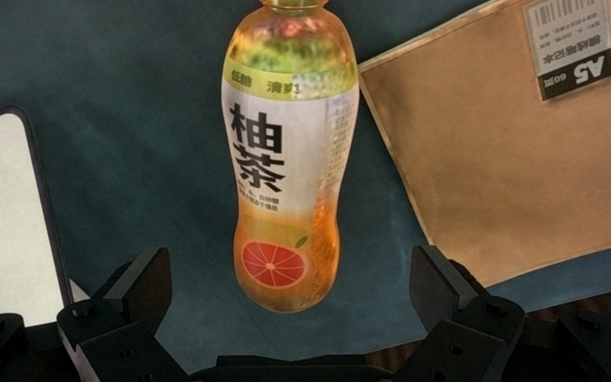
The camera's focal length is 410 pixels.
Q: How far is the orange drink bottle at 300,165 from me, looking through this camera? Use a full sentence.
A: The camera is separated from the orange drink bottle at 300,165 by 19.1 centimetres.
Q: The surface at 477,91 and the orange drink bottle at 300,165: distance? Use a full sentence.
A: The vector from the surface at 477,91 to the orange drink bottle at 300,165 has a length of 11.3 centimetres.
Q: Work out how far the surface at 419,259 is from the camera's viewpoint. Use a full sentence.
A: The camera sees the surface at 419,259 at a depth of 13.8 centimetres.
